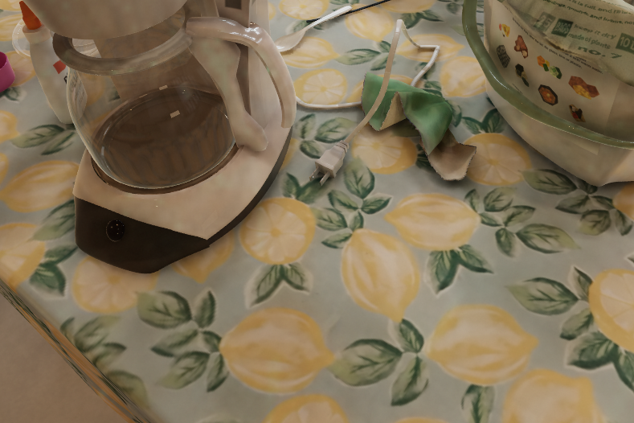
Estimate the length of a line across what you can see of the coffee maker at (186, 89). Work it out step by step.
Real size ≈ 18.1 cm
Edge pixels: (71, 117), (286, 66)
Size in the image = sqrt((286 - 71)^2 + (117 - 66)^2) = 221 px
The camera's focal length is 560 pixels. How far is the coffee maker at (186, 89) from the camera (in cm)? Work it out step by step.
Depth = focal length * real size / size in the image = 560 * 18.1 / 221 = 45.9 cm
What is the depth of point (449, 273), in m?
0.496
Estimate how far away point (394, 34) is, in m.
0.585
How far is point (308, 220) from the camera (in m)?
0.542
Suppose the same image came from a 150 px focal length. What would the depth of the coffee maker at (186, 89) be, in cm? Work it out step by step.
Depth = focal length * real size / size in the image = 150 * 18.1 / 221 = 12.3 cm
